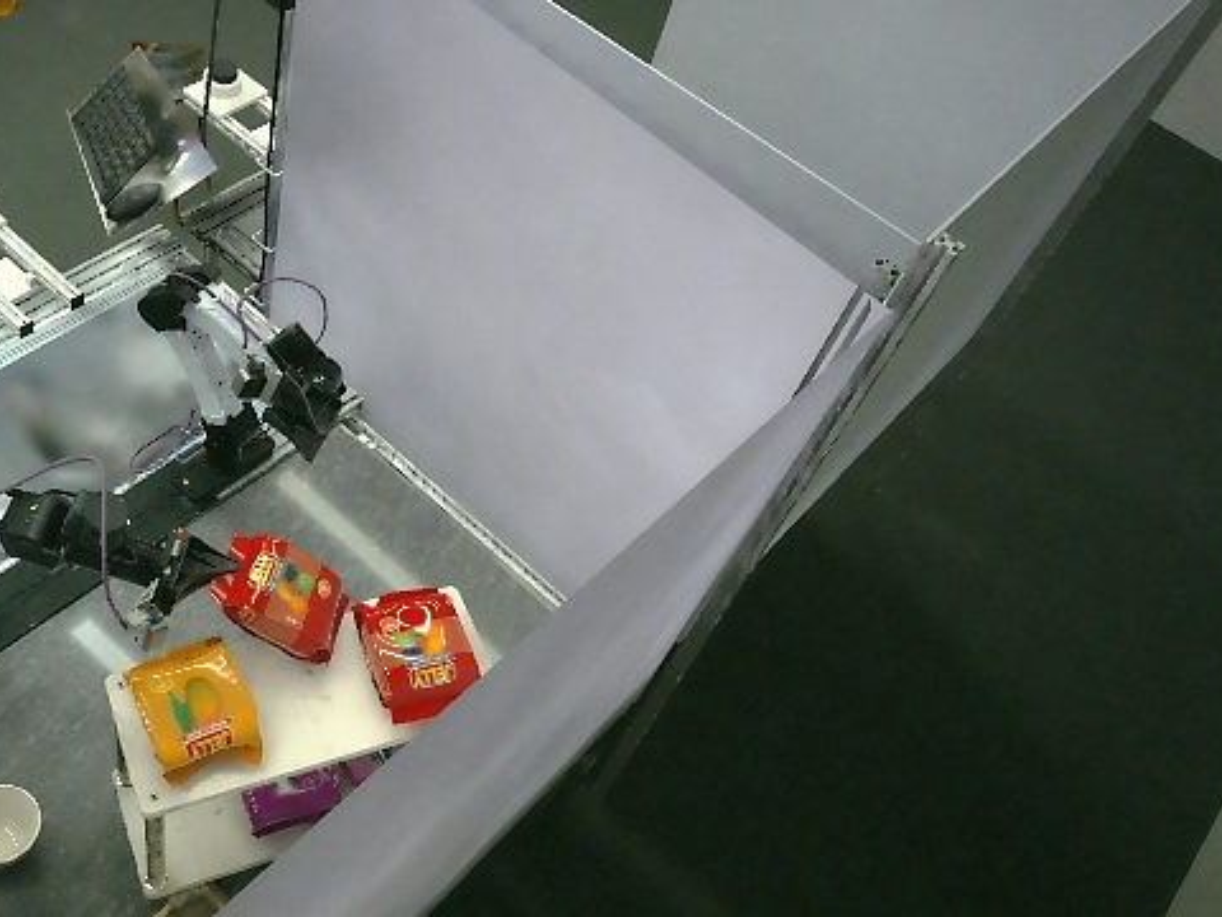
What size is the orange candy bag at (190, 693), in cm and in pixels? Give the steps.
Physical span: about 15.2 cm
Endpoints: (174, 649), (216, 758)
Span in the image = sqrt((216 - 174)^2 + (758 - 649)^2) = 117 px
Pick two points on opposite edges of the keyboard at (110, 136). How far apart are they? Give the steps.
Physical span: about 12.3 cm
Endpoints: (81, 148), (147, 123)
Span in the image = sqrt((147 - 81)^2 + (148 - 123)^2) = 71 px
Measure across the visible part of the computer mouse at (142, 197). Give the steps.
Physical span: about 10.8 cm
Endpoints: (107, 216), (164, 187)
Span in the image = sqrt((164 - 107)^2 + (216 - 187)^2) = 64 px
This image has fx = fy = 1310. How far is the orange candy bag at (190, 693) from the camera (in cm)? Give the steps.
Distance from the camera = focal length * physical span / span in the image = 1310 * 15.2 / 117 = 170.2 cm
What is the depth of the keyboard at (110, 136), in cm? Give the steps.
Distance from the camera = focal length * physical span / span in the image = 1310 * 12.3 / 71 = 226.9 cm
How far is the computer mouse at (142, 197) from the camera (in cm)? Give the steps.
Distance from the camera = focal length * physical span / span in the image = 1310 * 10.8 / 64 = 221.1 cm
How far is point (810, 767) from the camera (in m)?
3.051
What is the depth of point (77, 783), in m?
1.959
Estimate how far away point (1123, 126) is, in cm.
251.0
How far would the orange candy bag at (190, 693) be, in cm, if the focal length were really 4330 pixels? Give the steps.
Distance from the camera = focal length * physical span / span in the image = 4330 * 15.2 / 117 = 562.5 cm
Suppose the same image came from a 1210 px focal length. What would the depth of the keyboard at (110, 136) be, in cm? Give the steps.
Distance from the camera = focal length * physical span / span in the image = 1210 * 12.3 / 71 = 209.6 cm
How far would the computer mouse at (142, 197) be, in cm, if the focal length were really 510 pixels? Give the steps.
Distance from the camera = focal length * physical span / span in the image = 510 * 10.8 / 64 = 86.1 cm
